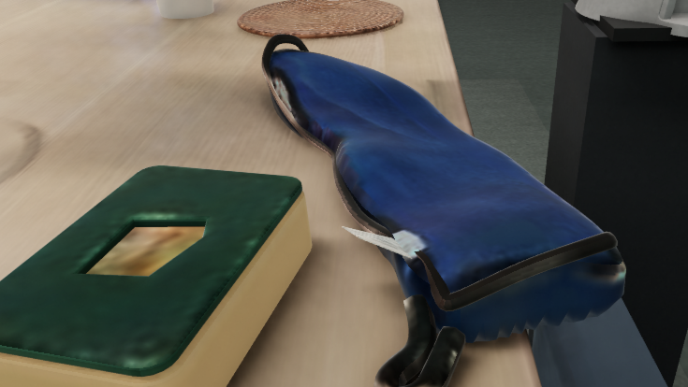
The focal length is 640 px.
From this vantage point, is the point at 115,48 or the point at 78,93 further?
the point at 115,48

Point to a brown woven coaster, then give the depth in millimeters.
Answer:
(353, 17), 600 millimeters

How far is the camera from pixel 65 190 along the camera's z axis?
1.050ft

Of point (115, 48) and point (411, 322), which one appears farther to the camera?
point (115, 48)

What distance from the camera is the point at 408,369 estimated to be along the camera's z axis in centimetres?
18.5

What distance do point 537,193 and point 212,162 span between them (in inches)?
6.77

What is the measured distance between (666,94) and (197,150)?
1.358 ft

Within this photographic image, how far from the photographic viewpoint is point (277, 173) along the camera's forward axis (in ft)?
1.061

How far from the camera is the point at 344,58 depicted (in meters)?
0.499

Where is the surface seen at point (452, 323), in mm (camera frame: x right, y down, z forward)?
(34, 41, 198)

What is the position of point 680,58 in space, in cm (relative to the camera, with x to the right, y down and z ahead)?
(28.7, -11.6, 52.9)

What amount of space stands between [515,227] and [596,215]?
1.431ft

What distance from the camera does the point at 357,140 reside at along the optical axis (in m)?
0.315

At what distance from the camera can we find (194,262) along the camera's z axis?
0.656ft

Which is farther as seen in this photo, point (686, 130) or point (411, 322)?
point (686, 130)

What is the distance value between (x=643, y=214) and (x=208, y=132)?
43.5cm

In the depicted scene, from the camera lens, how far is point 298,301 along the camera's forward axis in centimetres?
22.9

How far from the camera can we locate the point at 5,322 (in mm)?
180
